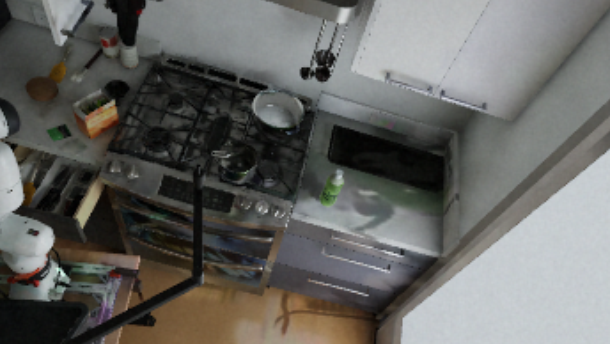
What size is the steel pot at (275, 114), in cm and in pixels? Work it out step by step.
Actual size: about 22.1 cm
Edges: (254, 114), (303, 114)
Size in pixels = 303 - 254 = 49 px
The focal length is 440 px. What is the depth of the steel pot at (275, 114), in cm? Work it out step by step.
Depth = focal length * actual size / size in pixels = 440 * 22.1 / 49 = 198.4 cm
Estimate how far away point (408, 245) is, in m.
1.885
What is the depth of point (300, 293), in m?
2.548
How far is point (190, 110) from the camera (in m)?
2.020
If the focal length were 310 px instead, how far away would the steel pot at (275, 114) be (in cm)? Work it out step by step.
Depth = focal length * actual size / size in pixels = 310 * 22.1 / 49 = 139.8 cm
